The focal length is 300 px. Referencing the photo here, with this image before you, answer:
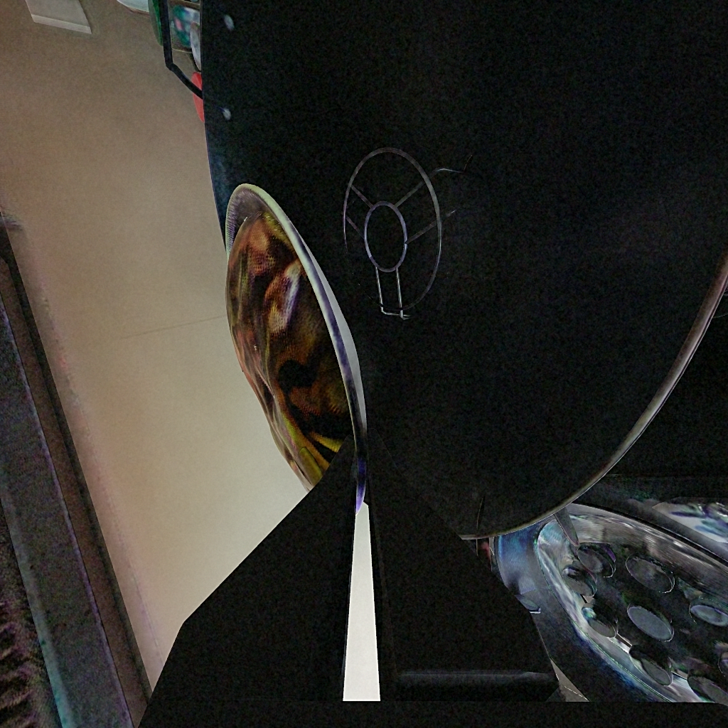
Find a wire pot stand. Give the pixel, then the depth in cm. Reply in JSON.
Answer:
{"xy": [397, 266], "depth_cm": 26.8}

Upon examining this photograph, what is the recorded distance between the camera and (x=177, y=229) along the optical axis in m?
0.506

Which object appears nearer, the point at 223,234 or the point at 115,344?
the point at 223,234

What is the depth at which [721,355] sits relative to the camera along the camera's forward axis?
0.628 feet

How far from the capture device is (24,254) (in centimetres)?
40.2

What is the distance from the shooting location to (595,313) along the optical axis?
123 mm

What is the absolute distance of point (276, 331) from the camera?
4.48 inches

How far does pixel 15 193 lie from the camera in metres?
0.423

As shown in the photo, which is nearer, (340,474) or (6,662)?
(340,474)

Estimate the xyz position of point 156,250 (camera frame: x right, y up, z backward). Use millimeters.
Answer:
(-334, 182, -478)

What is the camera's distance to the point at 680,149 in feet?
0.262

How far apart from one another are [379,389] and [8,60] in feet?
2.669

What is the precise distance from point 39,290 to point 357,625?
622mm

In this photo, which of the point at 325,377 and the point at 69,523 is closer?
the point at 325,377

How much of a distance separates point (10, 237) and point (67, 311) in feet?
0.422

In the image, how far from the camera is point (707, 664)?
0.792 feet

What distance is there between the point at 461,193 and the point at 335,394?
0.220 m

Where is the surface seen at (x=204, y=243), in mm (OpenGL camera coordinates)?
(-277, 209, -517)
